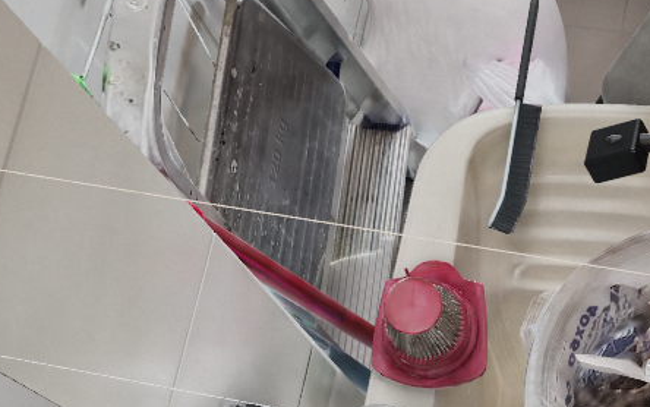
Which is further off, the point at (340, 355) or the red vacuum filter at (429, 300)?
(a) the point at (340, 355) (b) the red vacuum filter at (429, 300)
Answer: a
Not the pixel distance, the real one: how far is the red vacuum filter at (429, 300) from the point at (549, 27)?
(a) 0.8 feet (b) 5.3 feet (c) 2.8 feet (d) 1.5 feet
Answer: c
What's the distance to the point at (445, 25) from the camera position?
(a) 6.8 feet (b) 13.6 feet (c) 1.7 feet (d) 3.4 feet
Answer: a
Is the point at (549, 27) or the point at (126, 111) the nearer one?
(a) the point at (549, 27) (b) the point at (126, 111)
Answer: b
How far into the scene is the point at (621, 34), counting from the camera?
(a) 11.7 feet (b) 8.0 feet
Answer: b
Is it the case that the point at (549, 295) lies farther from the camera than the point at (502, 66)?
(a) No (b) Yes
Answer: a
Please give distance of the point at (340, 355) from the point at (549, 295).
(a) 1.4 feet (b) 0.3 feet (c) 0.7 feet (d) 2.8 feet
Answer: a
